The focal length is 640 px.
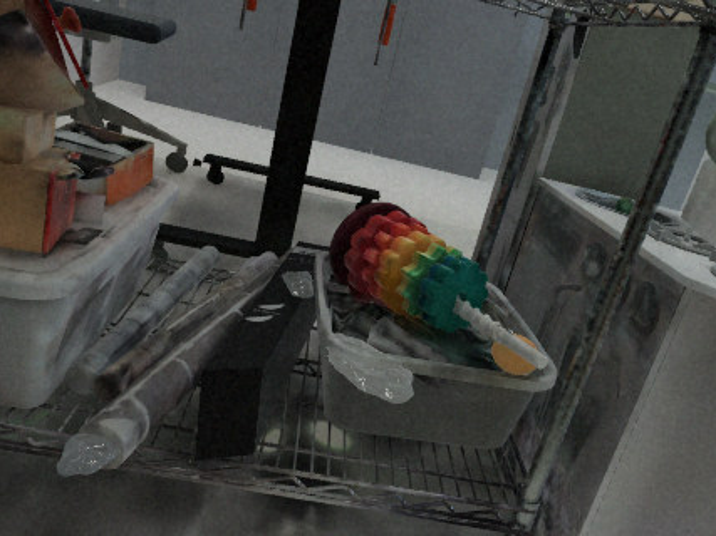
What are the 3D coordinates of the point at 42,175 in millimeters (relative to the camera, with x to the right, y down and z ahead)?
(-330, -97, 683)

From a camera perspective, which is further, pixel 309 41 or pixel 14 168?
pixel 309 41

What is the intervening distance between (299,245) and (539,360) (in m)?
0.504

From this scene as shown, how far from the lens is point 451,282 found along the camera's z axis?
81.8cm

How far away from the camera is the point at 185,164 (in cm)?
223.3

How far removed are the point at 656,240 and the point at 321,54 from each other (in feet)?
2.621

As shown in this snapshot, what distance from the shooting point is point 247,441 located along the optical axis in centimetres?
71.0

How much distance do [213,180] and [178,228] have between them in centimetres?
74.2

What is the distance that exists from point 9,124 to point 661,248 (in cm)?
74.6

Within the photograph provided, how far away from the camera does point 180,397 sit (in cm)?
75.1

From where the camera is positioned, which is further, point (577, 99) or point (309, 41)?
point (309, 41)

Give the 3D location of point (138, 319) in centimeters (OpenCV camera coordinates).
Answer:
(-28.9, 6.7, 85.7)

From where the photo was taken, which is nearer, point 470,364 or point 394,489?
point 394,489

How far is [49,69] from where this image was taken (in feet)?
2.280

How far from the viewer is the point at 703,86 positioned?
594mm

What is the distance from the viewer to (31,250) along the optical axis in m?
0.708

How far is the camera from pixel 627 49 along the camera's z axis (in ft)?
3.537
